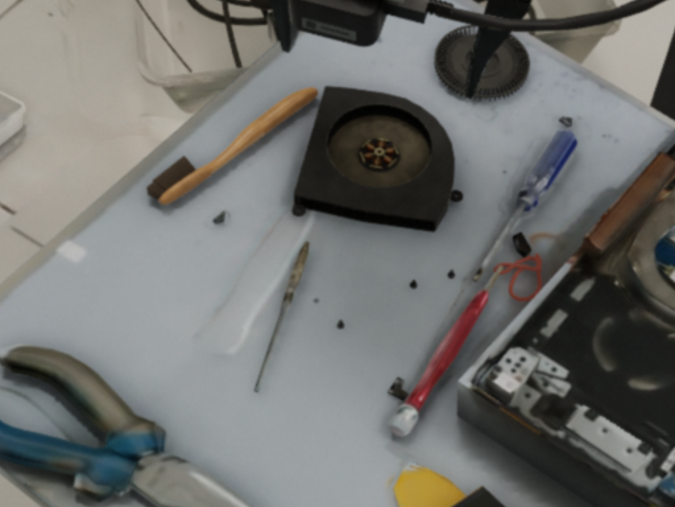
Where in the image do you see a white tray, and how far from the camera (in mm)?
(5, 108), 1100 mm

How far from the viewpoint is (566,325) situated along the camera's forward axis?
65.9 cm

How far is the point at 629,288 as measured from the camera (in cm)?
67.5

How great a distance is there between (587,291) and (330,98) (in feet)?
0.649

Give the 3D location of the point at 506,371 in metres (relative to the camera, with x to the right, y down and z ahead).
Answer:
(0.083, 0.058, 0.626)

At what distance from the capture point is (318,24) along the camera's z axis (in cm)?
58.3

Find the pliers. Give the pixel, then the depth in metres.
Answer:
[129,450], 0.636 metres

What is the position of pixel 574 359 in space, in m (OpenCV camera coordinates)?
(0.121, 0.054, 0.646)

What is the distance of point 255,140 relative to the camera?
29.59 inches

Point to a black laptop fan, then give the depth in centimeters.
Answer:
(359, 168), 74.7 centimeters

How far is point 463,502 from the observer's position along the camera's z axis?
61.9 centimetres

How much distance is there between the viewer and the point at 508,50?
79.5 centimetres

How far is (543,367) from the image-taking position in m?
0.642

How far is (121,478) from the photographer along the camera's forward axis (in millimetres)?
629
